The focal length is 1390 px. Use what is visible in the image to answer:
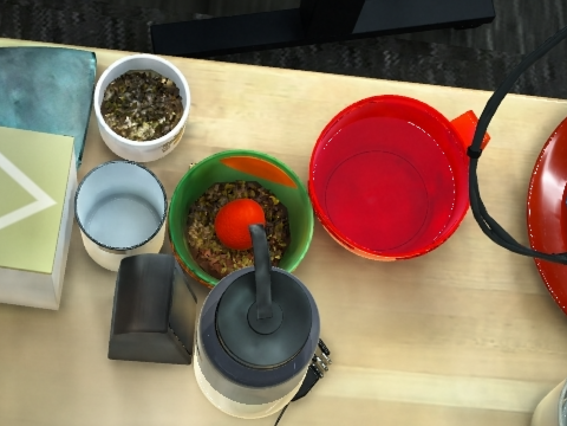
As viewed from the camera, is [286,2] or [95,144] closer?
[95,144]

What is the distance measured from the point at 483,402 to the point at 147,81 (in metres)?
0.40

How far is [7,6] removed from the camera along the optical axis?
2.29 metres

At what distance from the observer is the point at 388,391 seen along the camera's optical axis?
1.19 metres

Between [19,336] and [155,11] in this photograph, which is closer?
[19,336]

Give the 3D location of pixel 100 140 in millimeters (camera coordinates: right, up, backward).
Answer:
(-160, 64, -1217)

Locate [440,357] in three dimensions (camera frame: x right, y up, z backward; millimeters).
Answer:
(135, -125, -1196)

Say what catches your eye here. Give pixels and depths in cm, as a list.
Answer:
- green bowl [300,225]: 117.1 cm
- white cup [111,226]: 119.5 cm
- red container [403,152]: 119.5 cm
- small white bowl [164,144]: 117.9 cm

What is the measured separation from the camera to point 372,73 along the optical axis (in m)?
2.31

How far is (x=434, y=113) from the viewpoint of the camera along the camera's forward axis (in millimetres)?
1167

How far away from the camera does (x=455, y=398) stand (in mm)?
1188

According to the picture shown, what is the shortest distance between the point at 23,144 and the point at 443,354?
0.40m

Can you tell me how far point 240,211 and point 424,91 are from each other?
0.746ft

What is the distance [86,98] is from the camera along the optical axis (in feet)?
3.93

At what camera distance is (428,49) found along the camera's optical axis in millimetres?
2327

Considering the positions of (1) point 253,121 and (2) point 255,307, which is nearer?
(2) point 255,307

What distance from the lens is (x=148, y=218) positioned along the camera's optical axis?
1.20 meters

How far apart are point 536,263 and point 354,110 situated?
206 mm
